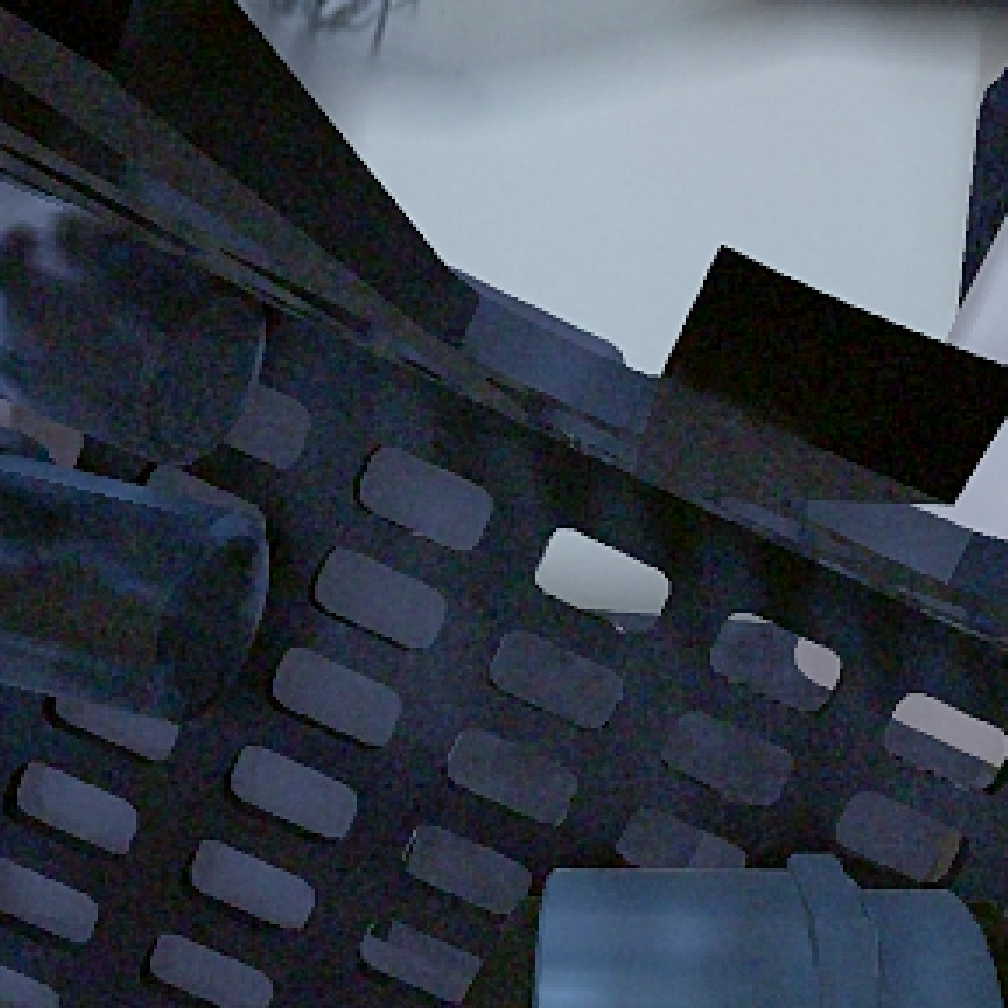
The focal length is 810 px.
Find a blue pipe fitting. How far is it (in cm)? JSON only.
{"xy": [715, 964], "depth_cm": 9.7}
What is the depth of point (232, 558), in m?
0.113
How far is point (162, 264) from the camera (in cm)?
9.5
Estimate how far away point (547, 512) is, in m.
0.119
